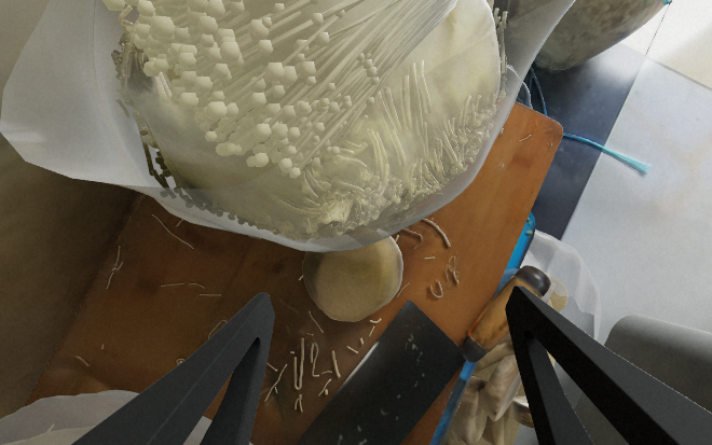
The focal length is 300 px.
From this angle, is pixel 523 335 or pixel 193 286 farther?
pixel 193 286

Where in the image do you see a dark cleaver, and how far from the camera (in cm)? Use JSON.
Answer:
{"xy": [427, 365], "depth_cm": 27.8}

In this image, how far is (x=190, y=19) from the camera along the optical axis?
0.091 meters

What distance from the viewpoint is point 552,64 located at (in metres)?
0.535

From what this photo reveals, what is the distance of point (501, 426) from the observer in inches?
15.29

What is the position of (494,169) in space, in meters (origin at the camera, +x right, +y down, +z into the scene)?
(0.142, -0.053, 0.294)

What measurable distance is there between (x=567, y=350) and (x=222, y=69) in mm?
125

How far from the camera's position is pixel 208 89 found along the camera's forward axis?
0.100 metres

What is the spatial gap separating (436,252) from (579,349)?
0.223 meters

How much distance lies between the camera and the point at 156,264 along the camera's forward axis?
0.304m

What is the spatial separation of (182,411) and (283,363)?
0.809ft

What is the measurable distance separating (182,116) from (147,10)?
0.091 m

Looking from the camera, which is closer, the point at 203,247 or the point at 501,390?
the point at 203,247

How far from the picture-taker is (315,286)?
26.6 cm

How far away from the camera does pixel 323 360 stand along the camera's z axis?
289mm

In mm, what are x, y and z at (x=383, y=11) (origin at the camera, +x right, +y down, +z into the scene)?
(11, -77, 110)

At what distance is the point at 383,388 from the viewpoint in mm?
280

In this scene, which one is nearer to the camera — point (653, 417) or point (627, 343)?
point (653, 417)
